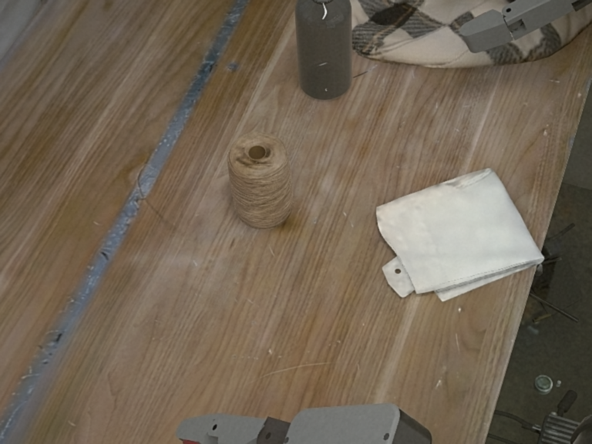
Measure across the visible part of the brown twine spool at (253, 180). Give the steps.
Real span ≈ 6.8 cm
Edges: (230, 183), (291, 177)
Span in the image = √((291 − 230)² + (183 − 177)²) = 61 px
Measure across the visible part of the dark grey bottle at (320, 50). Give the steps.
Real span ≈ 6.7 cm
Edges: (296, 50), (352, 50)
Span in the image = 352 − 296 = 56 px
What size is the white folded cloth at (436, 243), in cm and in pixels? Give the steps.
Real span ≈ 16.5 cm
Edges: (386, 263), (518, 211)
Span in the image = √((518 − 386)² + (263 − 211)²) = 142 px
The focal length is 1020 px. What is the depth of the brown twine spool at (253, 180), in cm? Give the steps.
Distance = focal length × real span ÷ span in the image = 1020 × 6.8 ÷ 61 = 113.7 cm
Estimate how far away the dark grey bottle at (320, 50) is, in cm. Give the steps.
Distance = focal length × real span ÷ span in the image = 1020 × 6.7 ÷ 56 = 122.0 cm
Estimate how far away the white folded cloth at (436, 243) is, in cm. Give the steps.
Distance = focal length × real span ÷ span in the image = 1020 × 16.5 ÷ 142 = 118.5 cm
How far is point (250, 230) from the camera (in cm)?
118.8
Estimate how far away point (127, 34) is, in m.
1.377
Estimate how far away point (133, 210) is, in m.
1.211
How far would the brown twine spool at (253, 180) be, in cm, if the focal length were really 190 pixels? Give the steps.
Distance = focal length × real span ÷ span in the image = 190 × 6.8 ÷ 61 = 21.2 cm
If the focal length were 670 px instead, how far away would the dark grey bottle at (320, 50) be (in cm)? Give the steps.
Distance = focal length × real span ÷ span in the image = 670 × 6.7 ÷ 56 = 80.2 cm
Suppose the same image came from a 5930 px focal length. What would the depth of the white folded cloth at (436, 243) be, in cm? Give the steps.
Distance = focal length × real span ÷ span in the image = 5930 × 16.5 ÷ 142 = 689.0 cm
